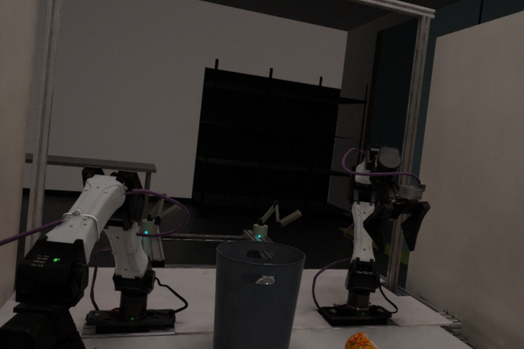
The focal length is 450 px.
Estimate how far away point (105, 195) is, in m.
0.761
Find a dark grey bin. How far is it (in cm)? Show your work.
Position in the image: (238, 297)
Endpoints: (215, 294), (297, 297)
Span in the image = √((297 - 215)² + (297 - 294)²) = 82 px
True span ≈ 17.0 cm
Distance from the camera = focal length · true span / span in the image = 450 · 17.0 / 82 = 93.3 cm
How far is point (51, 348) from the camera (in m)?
0.604
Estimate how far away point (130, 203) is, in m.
0.838
